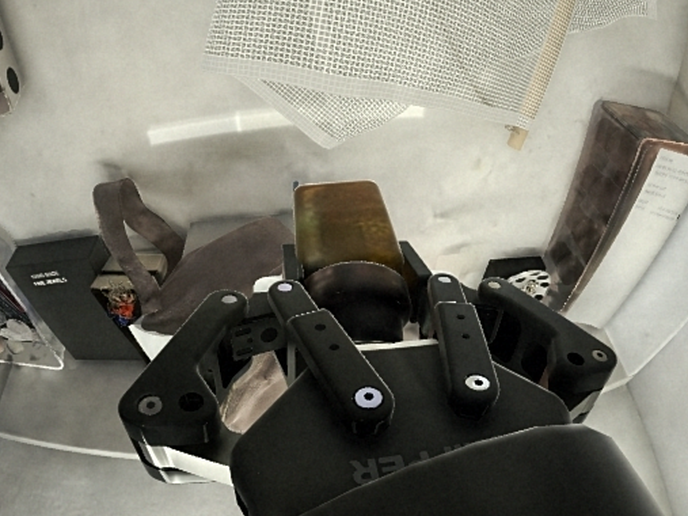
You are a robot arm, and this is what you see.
<question>distance camera pixel column 486, row 185
[metres] Use a full sentence.</question>
<answer>The estimated depth of pixel column 486, row 185 from the camera is 0.321 metres.</answer>
<question>distance camera the brown box seen at column 633, row 129
[metres] Use a full sentence.</question>
<answer>The estimated depth of the brown box seen at column 633, row 129 from the camera is 0.232 metres.</answer>
<question>distance camera the small amber bottle seen at column 329, row 220
[metres] Use a full sentence.</question>
<answer>The estimated depth of the small amber bottle seen at column 329, row 220 from the camera is 0.158 metres.</answer>
<question>distance camera pixel column 287, row 299
[metres] Use a full sentence.</question>
<answer>The estimated depth of pixel column 287, row 299 from the camera is 0.115 metres.</answer>
